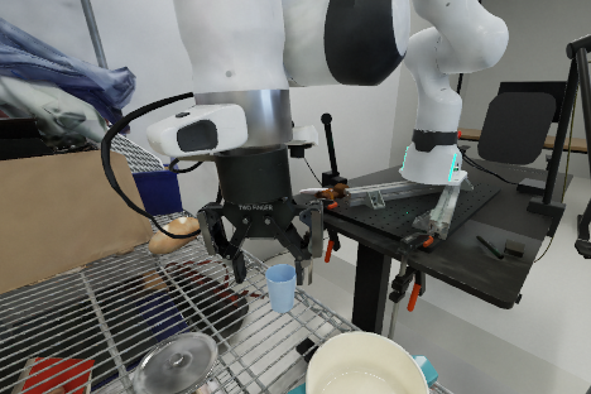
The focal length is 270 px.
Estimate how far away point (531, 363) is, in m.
1.180
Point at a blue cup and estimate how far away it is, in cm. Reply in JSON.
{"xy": [274, 275], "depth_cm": 45.0}
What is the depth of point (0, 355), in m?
0.772
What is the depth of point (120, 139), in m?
0.840
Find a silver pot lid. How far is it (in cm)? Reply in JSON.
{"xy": [187, 360], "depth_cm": 35.2}
